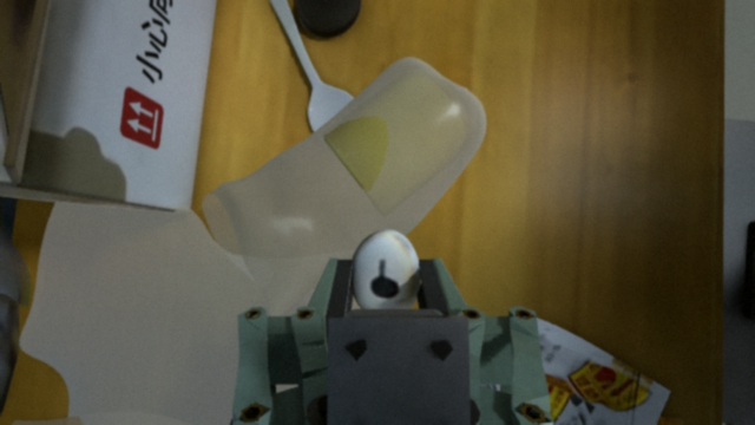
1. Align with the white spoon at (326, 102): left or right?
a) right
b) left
b
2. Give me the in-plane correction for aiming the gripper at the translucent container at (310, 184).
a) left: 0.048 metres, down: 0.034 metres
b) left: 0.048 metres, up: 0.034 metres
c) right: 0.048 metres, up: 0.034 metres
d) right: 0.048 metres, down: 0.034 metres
b
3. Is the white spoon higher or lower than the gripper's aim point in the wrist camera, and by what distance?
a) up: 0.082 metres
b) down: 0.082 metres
a
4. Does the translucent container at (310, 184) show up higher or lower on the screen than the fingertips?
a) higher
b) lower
a
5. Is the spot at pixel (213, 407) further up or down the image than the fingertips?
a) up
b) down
b
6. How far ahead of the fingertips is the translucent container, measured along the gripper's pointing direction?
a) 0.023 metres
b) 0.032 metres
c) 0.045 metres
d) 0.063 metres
d
